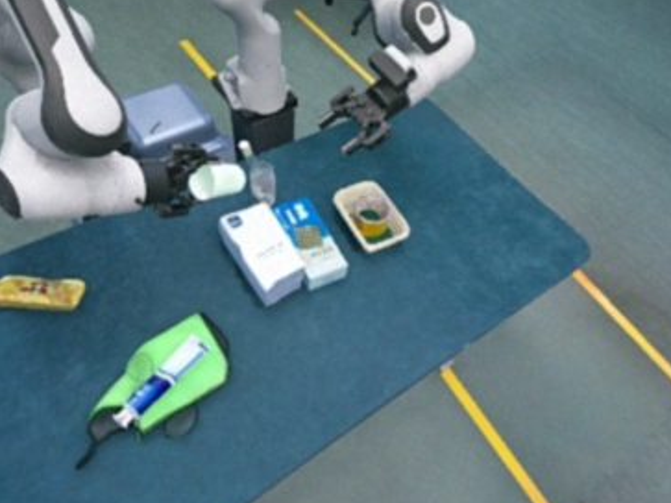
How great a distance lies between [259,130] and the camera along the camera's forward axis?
1354 millimetres

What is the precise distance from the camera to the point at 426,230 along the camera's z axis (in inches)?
46.10

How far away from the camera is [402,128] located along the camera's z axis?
1.38 metres

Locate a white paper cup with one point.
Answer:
[204, 185]

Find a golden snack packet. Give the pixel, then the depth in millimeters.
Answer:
(12, 296), 920 millimeters

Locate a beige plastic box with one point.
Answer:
(348, 196)

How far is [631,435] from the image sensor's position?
5.492 ft

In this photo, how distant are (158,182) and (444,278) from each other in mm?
664

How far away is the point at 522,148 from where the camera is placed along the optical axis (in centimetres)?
250.1

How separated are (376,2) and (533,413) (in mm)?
1480

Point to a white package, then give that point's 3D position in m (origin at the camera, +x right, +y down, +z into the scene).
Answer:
[267,246], at (-0.142, -0.010, 0.982)

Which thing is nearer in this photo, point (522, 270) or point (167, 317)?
point (167, 317)

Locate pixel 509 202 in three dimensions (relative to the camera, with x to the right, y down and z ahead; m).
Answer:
(0.475, -0.134, 1.251)

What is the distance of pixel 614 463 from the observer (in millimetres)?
1613

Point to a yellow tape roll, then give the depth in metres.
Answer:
[368,230], 1.089 metres

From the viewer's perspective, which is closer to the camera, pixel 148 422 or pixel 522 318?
pixel 148 422

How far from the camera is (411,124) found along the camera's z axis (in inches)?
54.74

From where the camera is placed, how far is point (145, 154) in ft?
4.05

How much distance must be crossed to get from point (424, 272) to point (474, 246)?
161 millimetres

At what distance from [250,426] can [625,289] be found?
6.166 ft

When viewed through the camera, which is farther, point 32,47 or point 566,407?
point 566,407

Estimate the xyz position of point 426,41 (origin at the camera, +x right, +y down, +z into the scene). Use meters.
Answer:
(0.169, -0.388, 0.859)
